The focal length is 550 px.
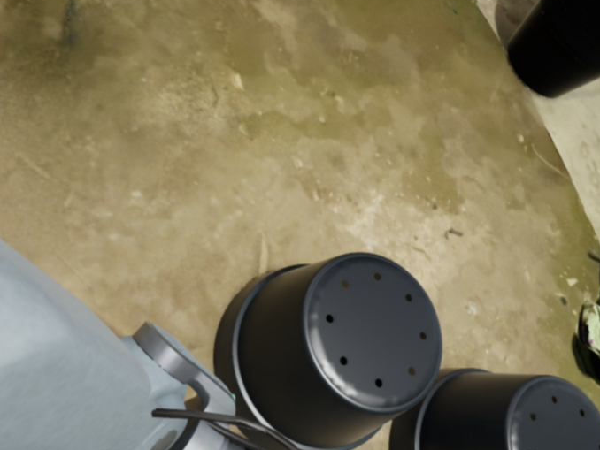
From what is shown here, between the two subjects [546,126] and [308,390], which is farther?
[546,126]

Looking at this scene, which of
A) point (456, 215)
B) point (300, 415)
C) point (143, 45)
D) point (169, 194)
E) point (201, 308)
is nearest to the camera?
point (300, 415)

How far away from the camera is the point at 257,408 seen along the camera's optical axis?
55.3cm

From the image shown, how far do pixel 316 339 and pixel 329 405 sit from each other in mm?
61

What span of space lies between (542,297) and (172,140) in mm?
601

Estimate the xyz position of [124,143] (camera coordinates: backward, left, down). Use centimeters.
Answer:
(-65.8, 20.7, -9.6)

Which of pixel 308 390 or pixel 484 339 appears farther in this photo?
pixel 484 339

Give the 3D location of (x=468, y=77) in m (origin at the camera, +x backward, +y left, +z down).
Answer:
(-0.998, -0.305, -0.268)

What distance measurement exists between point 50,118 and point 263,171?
0.842ft

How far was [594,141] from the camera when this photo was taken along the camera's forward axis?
42.93 inches

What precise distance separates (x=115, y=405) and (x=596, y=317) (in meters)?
0.78

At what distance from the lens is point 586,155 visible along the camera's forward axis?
1.06 meters

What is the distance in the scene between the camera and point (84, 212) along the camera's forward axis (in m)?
0.61

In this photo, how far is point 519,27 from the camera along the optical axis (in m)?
1.05

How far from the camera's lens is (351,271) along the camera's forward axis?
52.7 centimetres

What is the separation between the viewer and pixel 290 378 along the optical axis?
1.649 feet

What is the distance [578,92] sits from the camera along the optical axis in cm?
113.8
